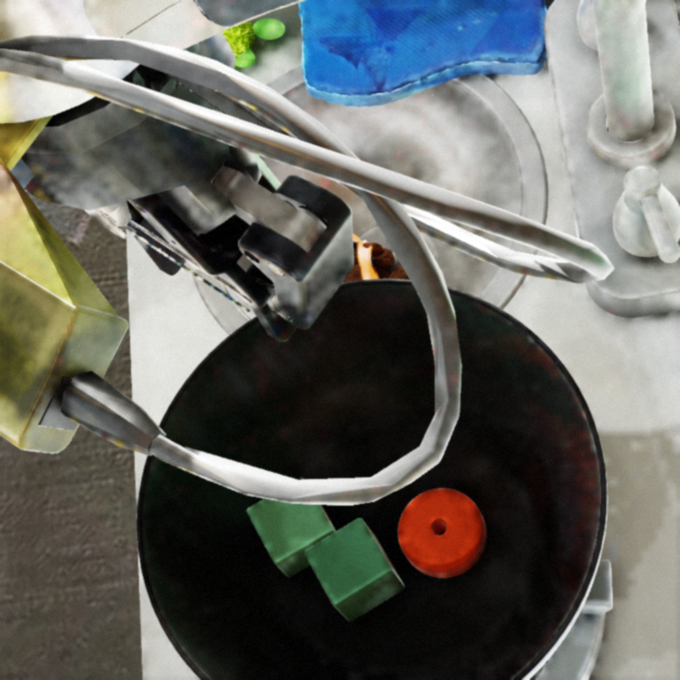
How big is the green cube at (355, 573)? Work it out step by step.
True span ≈ 3.4 cm
Edge pixels: (332, 533), (375, 606)
Span in the image = √((375 − 332)² + (606 − 533)²) = 85 px
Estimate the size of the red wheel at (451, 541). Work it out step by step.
True span ≈ 3.4 cm
Edge pixels: (410, 501), (474, 564)
Span in the image = √((474 − 410)² + (564 − 501)²) = 90 px
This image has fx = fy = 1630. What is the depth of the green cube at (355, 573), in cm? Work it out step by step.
Distance from the camera = focal length × true span ÷ span in the image = 1630 × 3.4 ÷ 85 = 65.2 cm
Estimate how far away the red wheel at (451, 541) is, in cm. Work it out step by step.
Distance from the camera = focal length × true span ÷ span in the image = 1630 × 3.4 ÷ 90 = 61.6 cm
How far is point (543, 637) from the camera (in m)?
0.584
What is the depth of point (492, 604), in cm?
61.2
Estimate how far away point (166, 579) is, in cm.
59.8
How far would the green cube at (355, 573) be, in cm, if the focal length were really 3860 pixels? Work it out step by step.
Distance from the camera = focal length × true span ÷ span in the image = 3860 × 3.4 ÷ 85 = 154.4 cm
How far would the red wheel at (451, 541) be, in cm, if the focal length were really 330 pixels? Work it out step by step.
Distance from the camera = focal length × true span ÷ span in the image = 330 × 3.4 ÷ 90 = 12.5 cm
